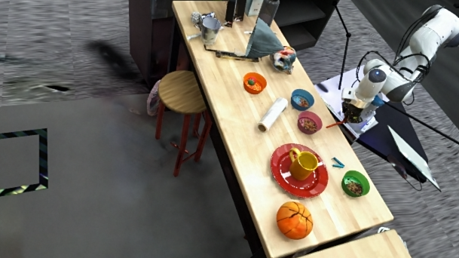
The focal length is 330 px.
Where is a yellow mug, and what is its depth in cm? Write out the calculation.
Pixel: (298, 164)
Edges: (303, 151), (303, 180)
Size in pixels = 180 - 151 = 29 px
Actual size: about 11.9 cm
Depth = focal length * actual size / size in pixels = 330 * 11.9 / 29 = 135.4 cm
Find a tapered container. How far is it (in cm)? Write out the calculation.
Pixel: (209, 23)
Edges: (204, 43), (213, 17)
Size in pixels = sqrt((213 - 204)^2 + (43 - 17)^2) = 28 px
Actual size: about 14.3 cm
Depth = focal length * actual size / size in pixels = 330 * 14.3 / 28 = 168.5 cm
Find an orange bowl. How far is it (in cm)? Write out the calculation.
Pixel: (260, 78)
Edges: (243, 83), (266, 83)
Size in pixels = 266 - 243 = 23 px
Actual size: about 11.5 cm
Depth = focal length * actual size / size in pixels = 330 * 11.5 / 23 = 165.0 cm
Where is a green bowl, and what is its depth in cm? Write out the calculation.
Pixel: (365, 182)
Edges: (341, 184), (369, 184)
Size in pixels = 369 - 341 = 28 px
Actual size: about 12.5 cm
Depth = focal length * actual size / size in pixels = 330 * 12.5 / 28 = 147.3 cm
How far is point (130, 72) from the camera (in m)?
2.830
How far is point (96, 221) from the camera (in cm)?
204.3
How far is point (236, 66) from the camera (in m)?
1.700
